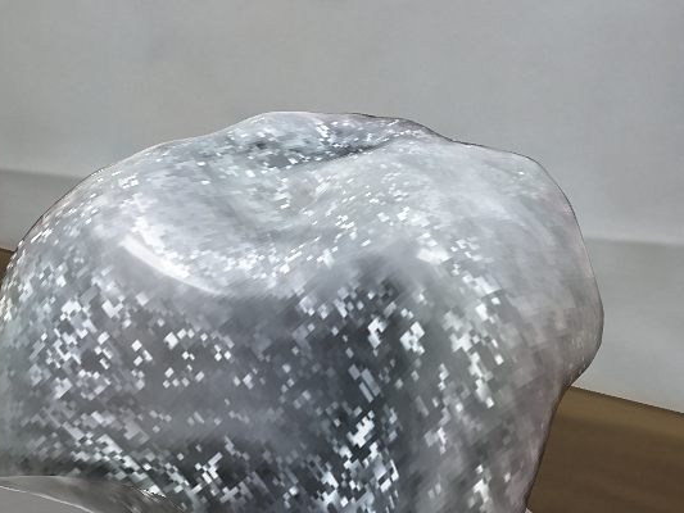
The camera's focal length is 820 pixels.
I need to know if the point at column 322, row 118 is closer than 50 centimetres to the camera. Yes.
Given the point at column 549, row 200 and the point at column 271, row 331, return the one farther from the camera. The point at column 549, row 200.
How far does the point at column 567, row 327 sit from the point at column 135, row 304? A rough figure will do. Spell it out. Ten centimetres.
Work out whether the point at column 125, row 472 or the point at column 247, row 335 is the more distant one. The point at column 125, row 472.
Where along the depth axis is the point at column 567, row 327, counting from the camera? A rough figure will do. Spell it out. Nineteen centimetres.
